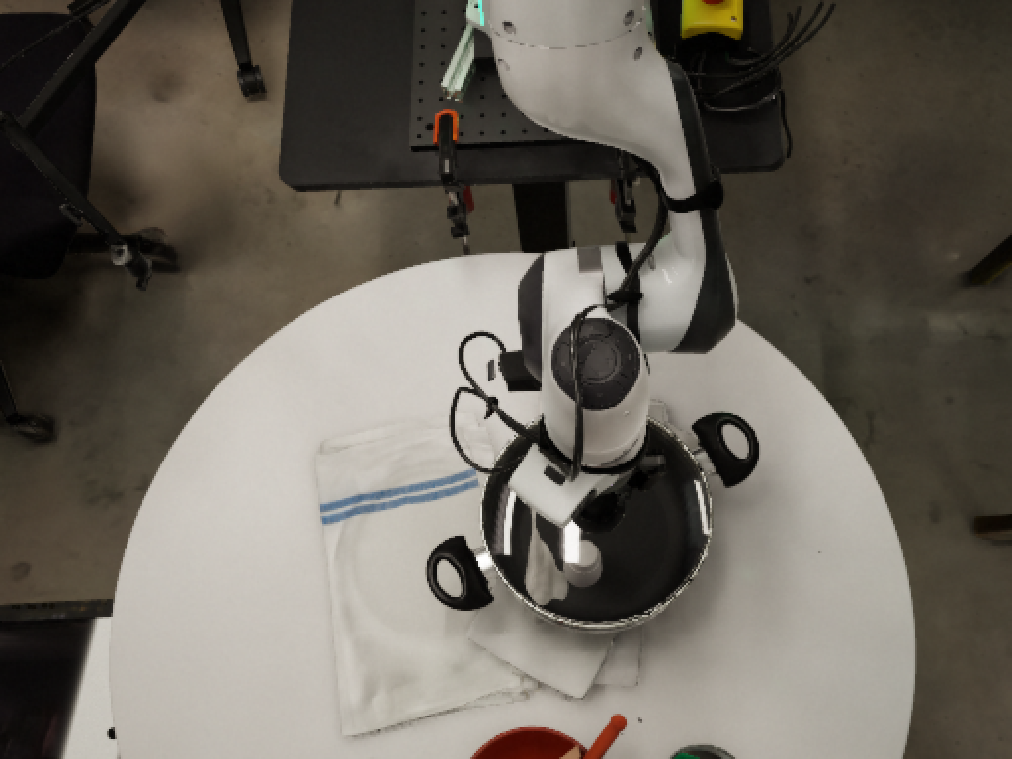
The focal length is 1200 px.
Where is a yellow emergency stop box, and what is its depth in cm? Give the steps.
Pixel: (698, 18)
Opposite edges: (682, 25), (742, 27)
Apparent size = √((742 − 682)² + (27 − 25)²) = 60 px
Actual size ≈ 7.0 cm
Distance = focal length × actual size ÷ apparent size = 1200 × 7.0 ÷ 60 = 140.0 cm
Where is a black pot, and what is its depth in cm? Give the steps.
Pixel: (471, 586)
Opposite edges: (444, 540), (476, 608)
Apparent size = √((476 − 444)² + (608 − 540)²) = 75 px
Actual size ≈ 7.9 cm
Distance = focal length × actual size ÷ apparent size = 1200 × 7.9 ÷ 75 = 126.4 cm
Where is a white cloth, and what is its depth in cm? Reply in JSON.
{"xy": [625, 645], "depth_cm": 132.0}
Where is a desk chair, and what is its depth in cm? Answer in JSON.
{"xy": [236, 24], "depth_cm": 241.3}
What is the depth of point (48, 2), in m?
2.593
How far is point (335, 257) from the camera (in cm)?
232.0
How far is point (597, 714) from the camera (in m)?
1.302
